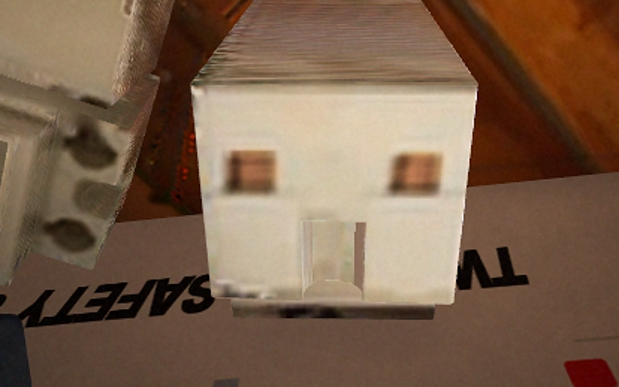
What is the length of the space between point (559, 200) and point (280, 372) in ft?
0.276

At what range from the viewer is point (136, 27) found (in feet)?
0.444

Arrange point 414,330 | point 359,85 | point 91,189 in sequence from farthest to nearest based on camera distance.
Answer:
point 91,189 > point 414,330 > point 359,85

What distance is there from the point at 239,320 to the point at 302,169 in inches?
2.13

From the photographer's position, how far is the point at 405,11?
128 millimetres

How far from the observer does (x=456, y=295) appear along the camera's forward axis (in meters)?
0.136

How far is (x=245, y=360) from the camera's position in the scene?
12.5 centimetres

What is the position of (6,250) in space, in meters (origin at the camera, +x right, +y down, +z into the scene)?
(-0.059, 0.011, 0.137)

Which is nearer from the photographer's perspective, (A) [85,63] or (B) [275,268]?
(B) [275,268]

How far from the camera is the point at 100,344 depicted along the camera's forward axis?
0.135 metres

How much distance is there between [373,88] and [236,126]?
0.018m

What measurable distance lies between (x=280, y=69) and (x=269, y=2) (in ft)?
0.166

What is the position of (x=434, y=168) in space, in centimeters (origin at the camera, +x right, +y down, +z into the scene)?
(1.7, -0.3, 9.1)

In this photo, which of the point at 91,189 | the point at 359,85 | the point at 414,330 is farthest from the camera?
the point at 91,189

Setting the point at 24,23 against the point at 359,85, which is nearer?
the point at 359,85

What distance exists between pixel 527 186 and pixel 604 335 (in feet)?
0.202

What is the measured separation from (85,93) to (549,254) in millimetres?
99

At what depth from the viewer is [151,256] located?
0.543 feet

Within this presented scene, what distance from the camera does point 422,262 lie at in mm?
98

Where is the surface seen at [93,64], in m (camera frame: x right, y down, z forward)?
(-0.041, -0.024, 0.132)

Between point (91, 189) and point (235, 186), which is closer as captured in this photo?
point (235, 186)

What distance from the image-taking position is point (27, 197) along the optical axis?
13.3 cm

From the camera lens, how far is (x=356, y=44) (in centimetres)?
10.5
